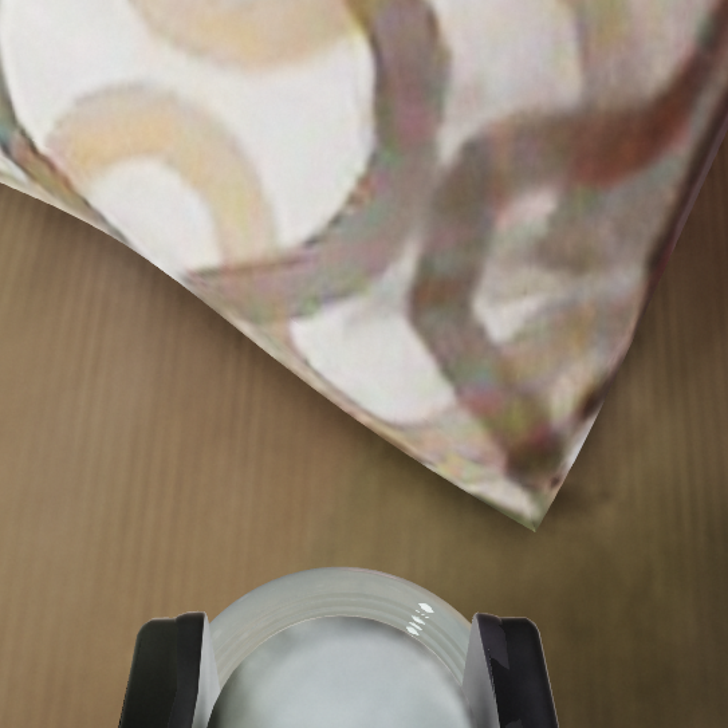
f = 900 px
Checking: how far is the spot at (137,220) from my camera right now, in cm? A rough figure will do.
30 centimetres
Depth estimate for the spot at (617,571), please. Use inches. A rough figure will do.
13 inches
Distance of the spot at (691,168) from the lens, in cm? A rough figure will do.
28 centimetres
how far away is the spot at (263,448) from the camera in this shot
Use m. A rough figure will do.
0.32 metres
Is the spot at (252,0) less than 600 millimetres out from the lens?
yes
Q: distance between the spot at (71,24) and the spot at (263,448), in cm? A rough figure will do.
15 centimetres
